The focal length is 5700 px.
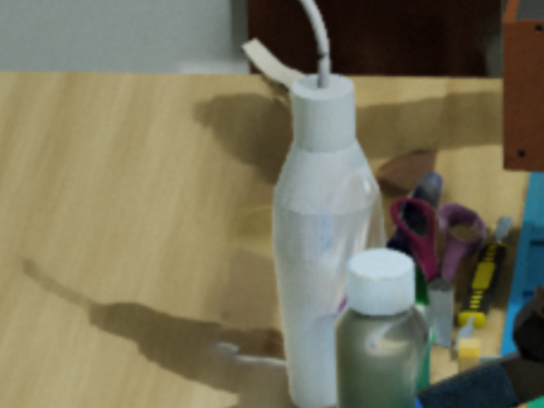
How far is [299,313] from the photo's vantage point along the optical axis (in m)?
2.950

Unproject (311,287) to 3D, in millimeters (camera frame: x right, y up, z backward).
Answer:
(20, -43, -2938)

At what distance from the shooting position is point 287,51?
3.725 m

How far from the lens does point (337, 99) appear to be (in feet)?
9.535

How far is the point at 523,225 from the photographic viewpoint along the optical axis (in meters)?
3.164

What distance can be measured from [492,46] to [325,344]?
0.781 m

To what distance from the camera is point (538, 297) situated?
2.543 metres

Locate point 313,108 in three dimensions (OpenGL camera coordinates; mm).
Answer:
(21, 49, -2907)

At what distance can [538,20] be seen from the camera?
2.956 metres

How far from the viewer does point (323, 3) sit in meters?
3.707

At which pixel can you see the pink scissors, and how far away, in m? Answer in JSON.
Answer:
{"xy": [435, 292], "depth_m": 3.083}

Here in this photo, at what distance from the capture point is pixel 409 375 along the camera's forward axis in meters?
2.887
